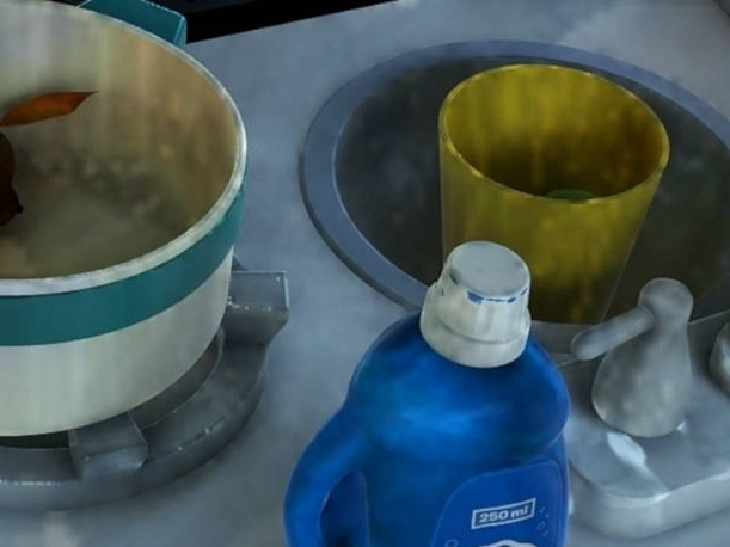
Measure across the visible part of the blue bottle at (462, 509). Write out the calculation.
Actual size ≈ 7.3 cm
Edges: (289, 477), (566, 529)
Size in the image = √((566 - 289)² + (529 - 477)²) = 282 px
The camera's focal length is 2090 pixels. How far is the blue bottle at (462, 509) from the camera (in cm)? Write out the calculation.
Distance from the camera = focal length × actual size / size in the image = 2090 × 7.3 / 282 = 54.1 cm
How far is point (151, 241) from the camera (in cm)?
61.4
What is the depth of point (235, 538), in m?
0.57
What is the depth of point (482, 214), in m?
0.68
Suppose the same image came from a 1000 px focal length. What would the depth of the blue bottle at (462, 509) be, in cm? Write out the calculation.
Distance from the camera = focal length × actual size / size in the image = 1000 × 7.3 / 282 = 25.9 cm
